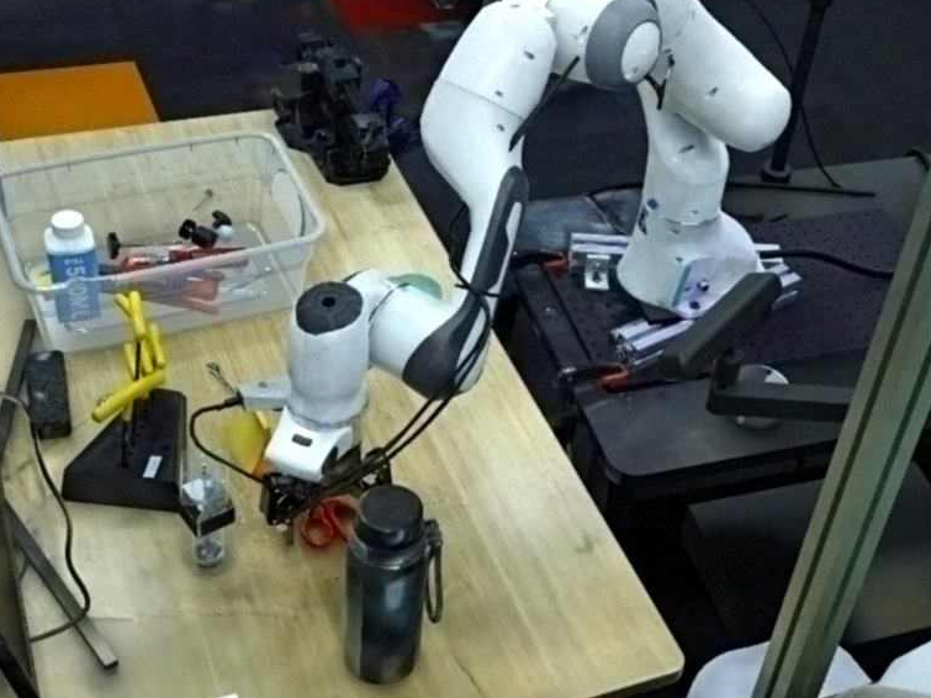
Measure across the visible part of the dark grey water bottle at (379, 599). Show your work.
Physical size ≈ 10.0 cm
Opposite edges: (345, 598), (442, 601)
Size in pixels = √((442 − 345)² + (601 − 598)²) = 97 px
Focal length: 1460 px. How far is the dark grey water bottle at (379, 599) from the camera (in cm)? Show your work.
Distance from the camera = focal length × physical size ÷ size in pixels = 1460 × 10.0 ÷ 97 = 150.5 cm
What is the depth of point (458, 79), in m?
1.530
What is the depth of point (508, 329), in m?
2.254
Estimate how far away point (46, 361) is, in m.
1.821
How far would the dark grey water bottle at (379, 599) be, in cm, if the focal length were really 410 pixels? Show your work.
Distance from the camera = focal length × physical size ÷ size in pixels = 410 × 10.0 ÷ 97 = 42.3 cm
